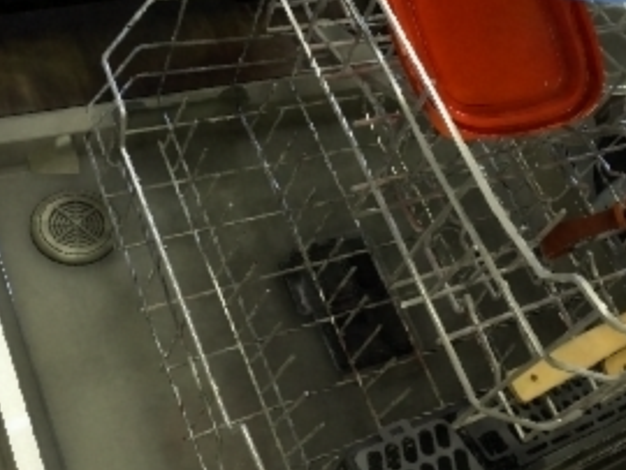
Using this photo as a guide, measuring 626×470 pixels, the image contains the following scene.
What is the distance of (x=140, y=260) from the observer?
990 millimetres

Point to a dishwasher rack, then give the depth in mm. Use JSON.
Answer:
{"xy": [124, 119], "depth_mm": 794}

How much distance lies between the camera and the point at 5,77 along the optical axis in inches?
49.27

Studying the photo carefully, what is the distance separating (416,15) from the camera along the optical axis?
611 mm

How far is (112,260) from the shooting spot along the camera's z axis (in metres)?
0.982

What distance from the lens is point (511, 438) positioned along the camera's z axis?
0.755m

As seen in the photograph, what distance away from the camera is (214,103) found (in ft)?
3.334

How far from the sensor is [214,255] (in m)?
1.015

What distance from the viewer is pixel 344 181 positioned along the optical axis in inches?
44.20
